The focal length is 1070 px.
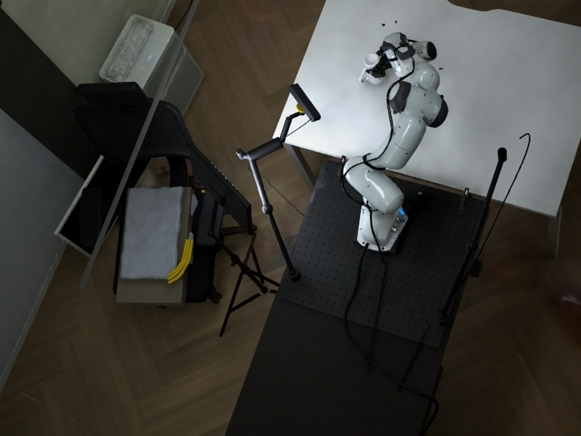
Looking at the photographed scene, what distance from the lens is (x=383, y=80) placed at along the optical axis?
441.9 centimetres

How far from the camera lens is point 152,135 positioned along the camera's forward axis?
14.688 ft

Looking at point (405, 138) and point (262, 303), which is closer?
point (405, 138)

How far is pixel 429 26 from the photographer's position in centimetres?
447.4

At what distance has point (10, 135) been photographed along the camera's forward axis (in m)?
4.603

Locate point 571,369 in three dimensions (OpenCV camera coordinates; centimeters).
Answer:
(122.0, 65.5, 464.2)

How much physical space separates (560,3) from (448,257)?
5.765 feet

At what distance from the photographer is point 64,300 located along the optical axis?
17.263 ft

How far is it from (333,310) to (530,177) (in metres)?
0.934

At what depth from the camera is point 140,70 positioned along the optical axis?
16.307ft

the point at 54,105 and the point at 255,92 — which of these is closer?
the point at 54,105

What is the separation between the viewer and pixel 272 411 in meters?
4.053

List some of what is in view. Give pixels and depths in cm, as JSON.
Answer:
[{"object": "white cup", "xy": [370, 60], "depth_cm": 432.6}]

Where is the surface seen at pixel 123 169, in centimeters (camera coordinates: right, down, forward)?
(-78.4, -22.6, 502.8)

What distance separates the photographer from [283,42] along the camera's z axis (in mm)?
5430

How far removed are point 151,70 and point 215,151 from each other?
0.579 m

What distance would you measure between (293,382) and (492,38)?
5.338ft

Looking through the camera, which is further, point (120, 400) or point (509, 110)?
point (120, 400)
